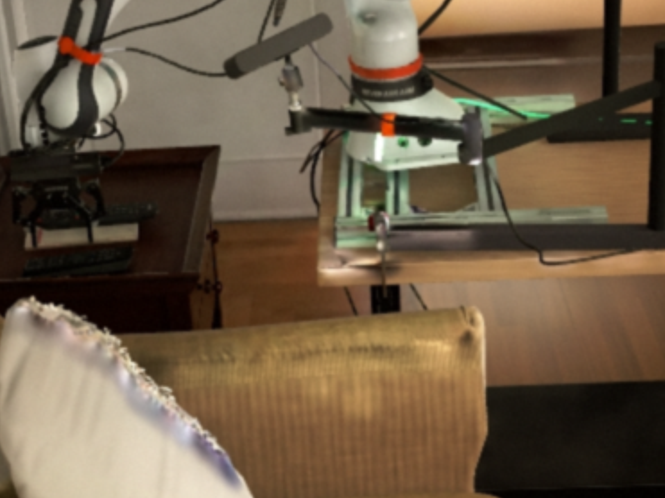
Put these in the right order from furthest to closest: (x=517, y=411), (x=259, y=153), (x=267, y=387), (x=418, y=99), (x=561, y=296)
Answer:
(x=259, y=153)
(x=561, y=296)
(x=517, y=411)
(x=418, y=99)
(x=267, y=387)

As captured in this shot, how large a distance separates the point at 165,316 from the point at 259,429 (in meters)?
0.444

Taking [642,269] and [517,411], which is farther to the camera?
[517,411]

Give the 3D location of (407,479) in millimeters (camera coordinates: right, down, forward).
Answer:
(105, 321, 2221)

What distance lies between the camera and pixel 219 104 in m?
4.045

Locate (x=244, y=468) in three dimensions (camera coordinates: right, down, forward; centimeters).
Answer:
(-12.1, 30.3, 219.8)

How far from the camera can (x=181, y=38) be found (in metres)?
3.964

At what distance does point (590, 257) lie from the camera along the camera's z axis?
2305 mm

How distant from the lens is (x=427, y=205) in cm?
258.8

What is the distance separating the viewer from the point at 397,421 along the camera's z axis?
217.6 cm

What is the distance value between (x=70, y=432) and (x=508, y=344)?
5.962 feet

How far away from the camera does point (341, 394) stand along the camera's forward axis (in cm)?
216.4

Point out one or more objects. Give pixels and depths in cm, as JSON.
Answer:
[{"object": "dark grey remote", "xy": [97, 260], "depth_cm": 254.4}]

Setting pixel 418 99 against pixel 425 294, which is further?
pixel 425 294

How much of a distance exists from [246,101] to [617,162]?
1536mm

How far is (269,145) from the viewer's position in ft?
13.444

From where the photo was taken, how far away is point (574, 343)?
11.681 ft

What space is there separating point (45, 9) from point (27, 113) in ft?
5.242
